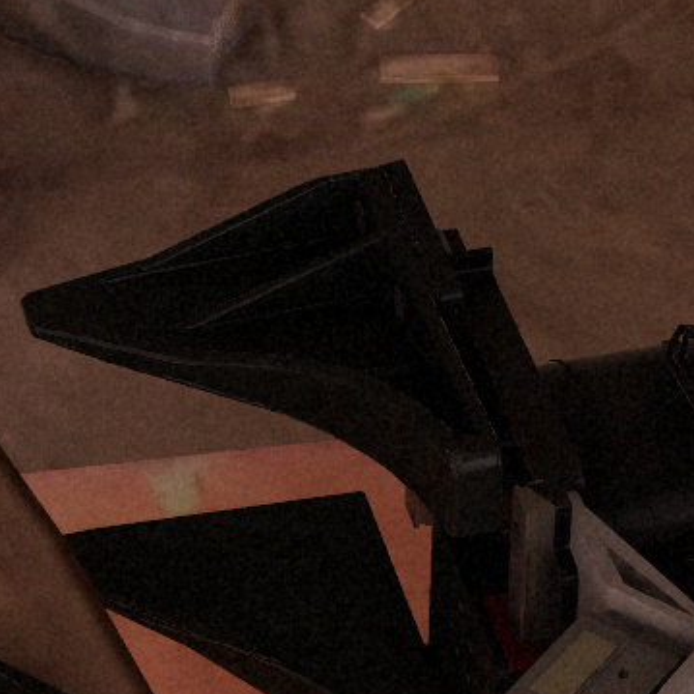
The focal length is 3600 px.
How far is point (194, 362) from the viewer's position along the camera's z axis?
0.75 meters

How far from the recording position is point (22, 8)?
120.3 cm

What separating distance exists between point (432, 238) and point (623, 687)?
0.371ft

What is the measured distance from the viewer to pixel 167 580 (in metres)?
0.82

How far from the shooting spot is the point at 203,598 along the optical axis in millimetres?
813

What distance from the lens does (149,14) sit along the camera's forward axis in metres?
1.19

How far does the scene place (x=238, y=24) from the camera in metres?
1.21

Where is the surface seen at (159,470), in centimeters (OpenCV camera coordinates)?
(-4.7, 3.1, 90.8)

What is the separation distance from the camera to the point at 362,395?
730 mm

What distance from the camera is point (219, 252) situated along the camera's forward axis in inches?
30.80

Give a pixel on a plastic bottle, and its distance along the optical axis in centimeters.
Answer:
(51, 8), 119.7 centimeters

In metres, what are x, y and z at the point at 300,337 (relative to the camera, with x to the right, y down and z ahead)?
(-0.010, -0.002, 0.763)
